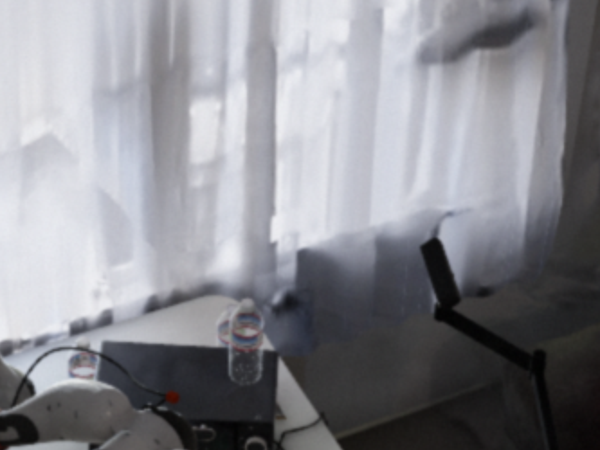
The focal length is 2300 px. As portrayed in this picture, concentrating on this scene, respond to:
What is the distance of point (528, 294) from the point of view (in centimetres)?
569.2

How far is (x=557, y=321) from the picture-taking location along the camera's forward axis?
19.096 ft

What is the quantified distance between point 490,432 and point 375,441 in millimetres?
291

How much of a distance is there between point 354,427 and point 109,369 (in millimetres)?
1310

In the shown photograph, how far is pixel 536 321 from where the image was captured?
5.777 m

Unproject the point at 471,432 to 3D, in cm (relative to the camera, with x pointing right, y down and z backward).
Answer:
(42.5, 51.7, -572.2)

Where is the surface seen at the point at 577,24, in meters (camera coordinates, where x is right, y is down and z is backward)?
(0.613, -0.444, -5.103)

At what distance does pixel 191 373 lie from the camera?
14.798 ft

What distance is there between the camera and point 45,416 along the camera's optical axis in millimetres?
3973

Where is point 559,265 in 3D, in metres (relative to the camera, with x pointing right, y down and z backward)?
(0.639, 0.100, -5.678)

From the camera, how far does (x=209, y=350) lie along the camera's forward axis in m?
4.561

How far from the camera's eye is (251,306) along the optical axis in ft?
14.360

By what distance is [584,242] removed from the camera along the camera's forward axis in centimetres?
566.6

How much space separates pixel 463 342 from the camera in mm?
5692
